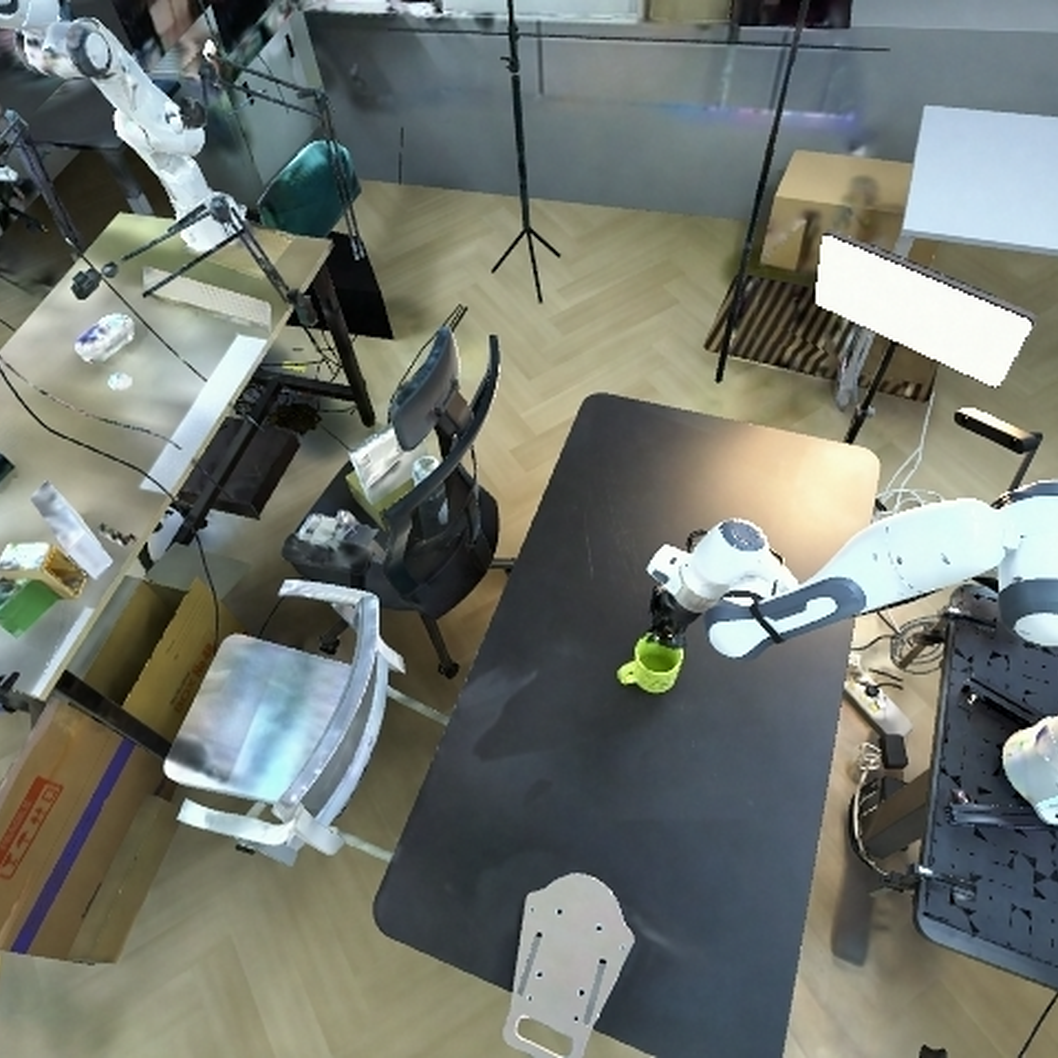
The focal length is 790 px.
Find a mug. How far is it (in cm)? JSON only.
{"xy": [660, 675], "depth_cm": 145.0}
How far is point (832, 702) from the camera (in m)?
1.494
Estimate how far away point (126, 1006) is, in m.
2.000
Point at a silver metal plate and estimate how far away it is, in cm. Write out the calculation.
Location: (567, 975)
Edges: (518, 958), (618, 976)
Apparent size = sqrt((618 - 518)^2 + (976 - 958)^2) = 102 px
Physical size: about 16.4 cm
Distance from the camera = focal length * physical size / apparent size = 790 * 16.4 / 102 = 127.0 cm
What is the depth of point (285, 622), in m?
2.547
